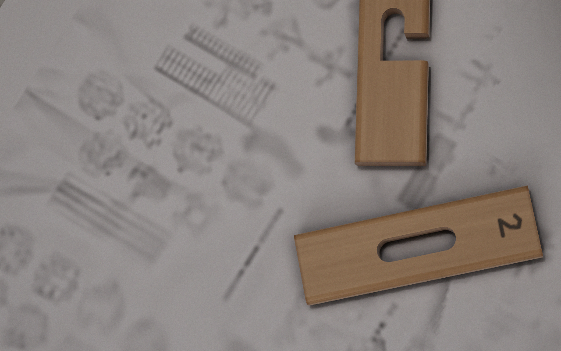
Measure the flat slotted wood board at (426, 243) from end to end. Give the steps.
Actual size ≈ 9.2 cm
Edges: (300, 270), (535, 221)
Apparent size = sqrt((535 - 300)^2 + (270 - 221)^2) = 240 px
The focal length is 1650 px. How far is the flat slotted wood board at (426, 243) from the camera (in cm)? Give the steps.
Depth = focal length * actual size / apparent size = 1650 * 9.2 / 240 = 63.2 cm
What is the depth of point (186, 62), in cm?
67.1
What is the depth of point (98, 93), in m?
0.675
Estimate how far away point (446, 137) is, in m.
0.645
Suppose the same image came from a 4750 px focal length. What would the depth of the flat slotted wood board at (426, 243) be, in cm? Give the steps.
Depth = focal length * actual size / apparent size = 4750 * 9.2 / 240 = 182.1 cm
